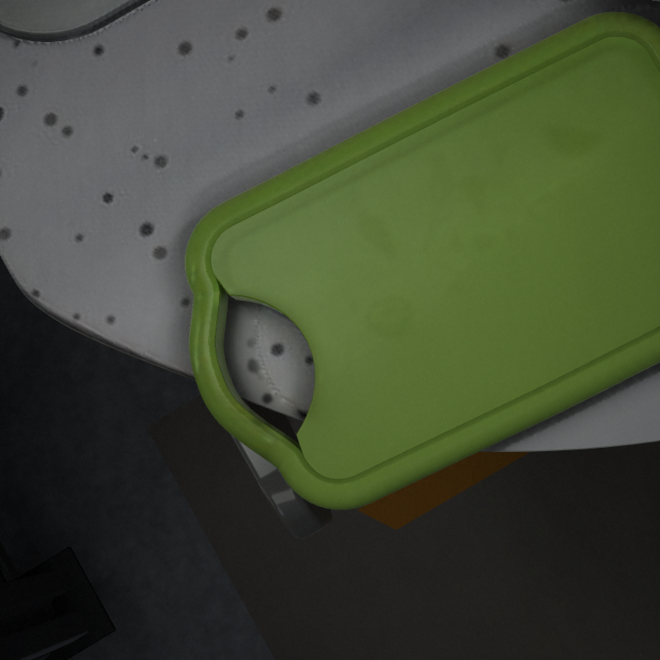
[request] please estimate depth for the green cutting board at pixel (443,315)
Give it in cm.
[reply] About 30.1 centimeters.
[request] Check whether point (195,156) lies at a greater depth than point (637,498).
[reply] No
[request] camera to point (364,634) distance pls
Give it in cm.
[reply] Estimated at 85.2 centimeters.
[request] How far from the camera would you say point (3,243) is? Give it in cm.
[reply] Approximately 32.5 centimeters.
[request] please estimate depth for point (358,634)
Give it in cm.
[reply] Around 85.3 centimeters.
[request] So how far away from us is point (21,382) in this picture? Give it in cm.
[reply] Roughly 89.3 centimeters.
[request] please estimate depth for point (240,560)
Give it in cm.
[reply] Close to 86.5 centimeters.
